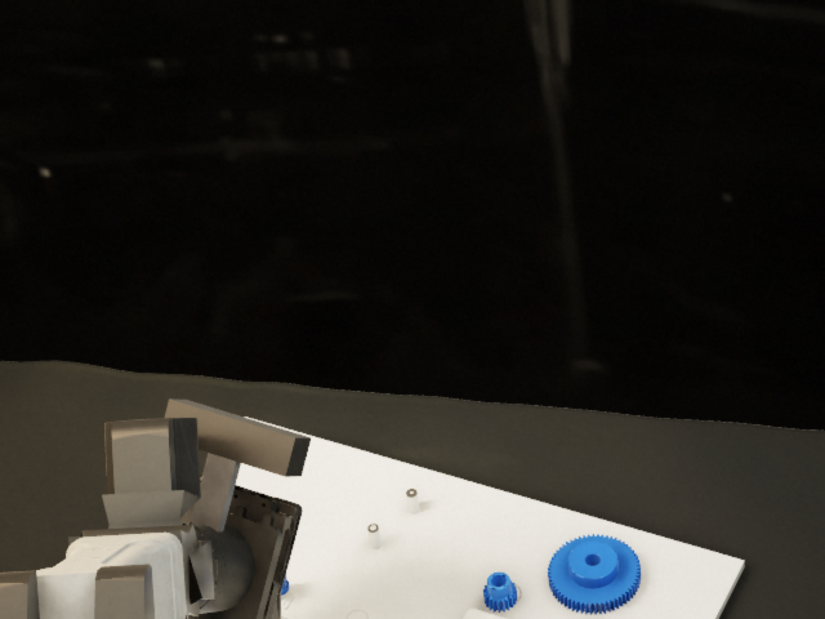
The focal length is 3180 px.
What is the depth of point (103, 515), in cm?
224.0
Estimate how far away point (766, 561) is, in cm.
214.7
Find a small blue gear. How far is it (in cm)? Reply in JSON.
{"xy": [496, 591], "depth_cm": 212.1}
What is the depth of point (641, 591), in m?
2.132
